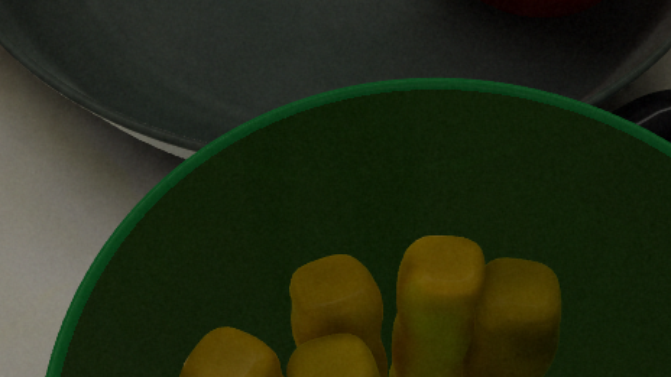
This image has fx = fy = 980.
The surface at column 511, row 18 vs the toy chip @ column 337, row 374: how much deeper into the scene is the first in meters? Leave out the unit.
Answer: 0.20
What's the distance from my viewpoint to the yellow toy fry @ column 527, row 317 in meters? Leave out the unit.
Answer: 0.12
in the picture how much farther away the surface at column 333, row 80 is than the surface at column 515, row 263
Answer in meters. Leave out the unit.
Answer: 0.18
Does the surface at column 276, row 62 fall at a range of less than 0.13 m from the camera? Answer yes or no.
Answer: No
Out of the surface at column 622, row 84 and the surface at column 112, row 80, which one is the farther away?
Answer: surface at column 112, row 80
i need the depth for the surface at column 54, row 234
Answer in meters. Leave out the unit.
Answer: 0.28
How far off is the surface at column 276, row 62 from the yellow toy fry @ column 527, row 317 in meters? Leave out the unit.
Answer: 0.20
